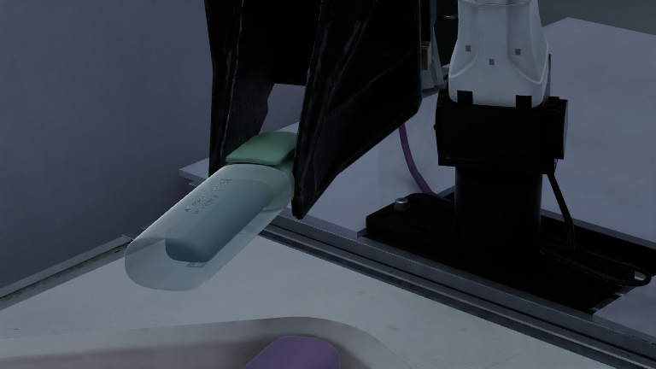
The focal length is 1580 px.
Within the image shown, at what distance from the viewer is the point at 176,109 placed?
129.2cm

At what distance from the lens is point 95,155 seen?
4.048 feet

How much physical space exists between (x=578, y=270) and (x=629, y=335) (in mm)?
79

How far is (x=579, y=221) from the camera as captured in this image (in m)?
1.201

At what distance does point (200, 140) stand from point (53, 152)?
0.159 m

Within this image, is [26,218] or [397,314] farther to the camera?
[26,218]

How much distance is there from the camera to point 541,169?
3.606 ft

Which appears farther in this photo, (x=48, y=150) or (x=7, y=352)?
(x=48, y=150)

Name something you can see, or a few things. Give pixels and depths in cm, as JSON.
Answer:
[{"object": "green capped marker", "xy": [202, 247], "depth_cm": 40.9}]

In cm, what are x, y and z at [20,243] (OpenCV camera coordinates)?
(-23.3, 4.5, 119.4)

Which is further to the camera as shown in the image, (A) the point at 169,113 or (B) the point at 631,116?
(B) the point at 631,116

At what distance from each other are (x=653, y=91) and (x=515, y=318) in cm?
45.6

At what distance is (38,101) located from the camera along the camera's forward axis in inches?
46.38

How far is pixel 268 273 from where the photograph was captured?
112.8cm

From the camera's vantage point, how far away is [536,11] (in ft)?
3.382

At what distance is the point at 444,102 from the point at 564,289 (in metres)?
0.153

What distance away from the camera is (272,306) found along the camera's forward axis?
42.53 inches

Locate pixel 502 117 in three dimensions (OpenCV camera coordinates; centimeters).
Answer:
(11.6, -4.5, 104.8)
